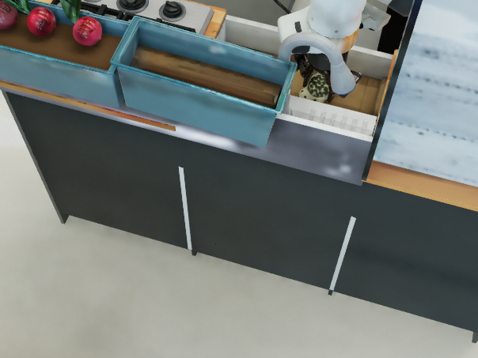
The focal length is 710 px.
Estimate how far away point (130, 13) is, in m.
1.313
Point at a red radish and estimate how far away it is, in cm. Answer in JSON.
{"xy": [40, 19], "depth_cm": 109.4}
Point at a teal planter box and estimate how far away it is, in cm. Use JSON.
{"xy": [193, 96], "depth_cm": 106.2}
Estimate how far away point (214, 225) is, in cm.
151.4
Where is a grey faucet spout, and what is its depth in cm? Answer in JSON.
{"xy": [338, 72], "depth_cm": 106.5}
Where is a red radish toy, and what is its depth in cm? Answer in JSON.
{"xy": [92, 29], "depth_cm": 108.4}
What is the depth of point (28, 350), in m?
1.590
